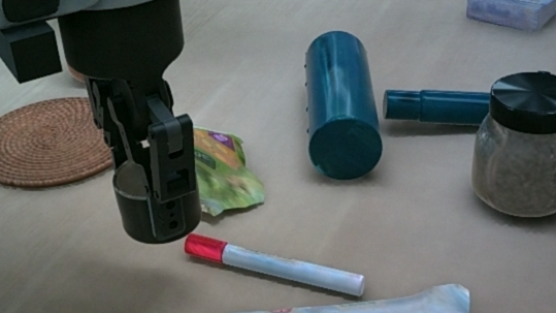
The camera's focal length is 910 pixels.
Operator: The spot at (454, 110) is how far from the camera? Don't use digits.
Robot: Eight hundred thirty millimetres
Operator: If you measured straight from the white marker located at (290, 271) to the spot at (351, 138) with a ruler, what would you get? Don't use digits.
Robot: One hundred forty-seven millimetres
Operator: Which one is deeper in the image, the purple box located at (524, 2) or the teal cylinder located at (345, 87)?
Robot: The purple box
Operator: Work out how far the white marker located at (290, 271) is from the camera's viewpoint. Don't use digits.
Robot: Six hundred sixty-eight millimetres
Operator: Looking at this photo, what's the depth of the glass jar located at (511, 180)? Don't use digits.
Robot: Seven hundred two millimetres
